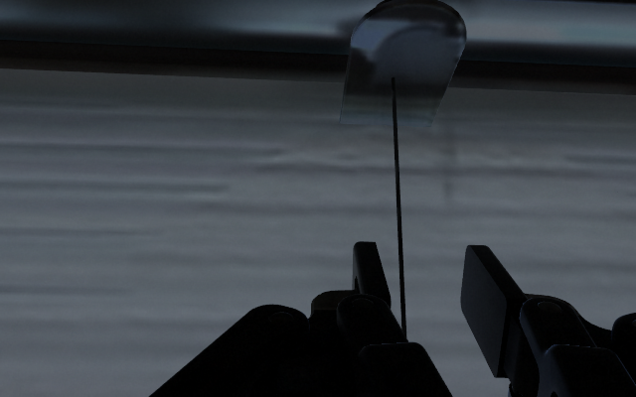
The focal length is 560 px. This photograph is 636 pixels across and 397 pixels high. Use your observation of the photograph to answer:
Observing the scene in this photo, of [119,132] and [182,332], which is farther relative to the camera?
[119,132]

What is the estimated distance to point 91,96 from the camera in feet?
0.775

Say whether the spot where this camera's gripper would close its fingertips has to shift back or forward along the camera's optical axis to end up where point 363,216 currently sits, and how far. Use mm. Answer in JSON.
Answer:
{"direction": "forward", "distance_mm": 45}

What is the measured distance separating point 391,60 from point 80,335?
14.1 centimetres

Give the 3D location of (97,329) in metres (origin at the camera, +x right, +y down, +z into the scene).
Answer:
(-0.075, 0.045, 0.191)

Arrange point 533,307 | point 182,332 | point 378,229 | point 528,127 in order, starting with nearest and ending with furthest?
point 533,307, point 182,332, point 378,229, point 528,127

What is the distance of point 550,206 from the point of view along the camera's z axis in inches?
8.80

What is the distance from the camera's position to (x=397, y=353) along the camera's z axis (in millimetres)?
99

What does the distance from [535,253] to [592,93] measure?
0.086m

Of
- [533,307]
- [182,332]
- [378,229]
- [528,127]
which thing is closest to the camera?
[533,307]

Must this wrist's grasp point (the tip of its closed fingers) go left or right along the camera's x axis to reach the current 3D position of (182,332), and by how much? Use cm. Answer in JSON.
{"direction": "left", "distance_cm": 7.7}

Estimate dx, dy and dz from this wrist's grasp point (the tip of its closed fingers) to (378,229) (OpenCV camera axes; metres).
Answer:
(-0.008, -0.011, 0.043)

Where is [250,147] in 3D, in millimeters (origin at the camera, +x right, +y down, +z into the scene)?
(-27, -21, 229)

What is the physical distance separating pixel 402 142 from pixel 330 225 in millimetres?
50

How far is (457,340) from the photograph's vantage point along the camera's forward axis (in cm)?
19.5

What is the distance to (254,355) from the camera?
105mm

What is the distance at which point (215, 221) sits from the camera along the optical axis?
213 millimetres

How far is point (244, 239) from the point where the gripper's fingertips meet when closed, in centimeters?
7.0

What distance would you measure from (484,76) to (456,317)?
105 mm

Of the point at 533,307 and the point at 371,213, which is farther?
the point at 371,213

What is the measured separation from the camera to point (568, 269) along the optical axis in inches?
8.30

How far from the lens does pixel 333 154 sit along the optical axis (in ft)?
0.753

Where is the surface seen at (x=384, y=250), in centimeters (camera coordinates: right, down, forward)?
(2.5, 2.0, 21.2)

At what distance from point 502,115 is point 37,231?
0.193 m

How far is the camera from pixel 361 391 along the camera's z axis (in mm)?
102

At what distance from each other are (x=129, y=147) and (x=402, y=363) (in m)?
0.166
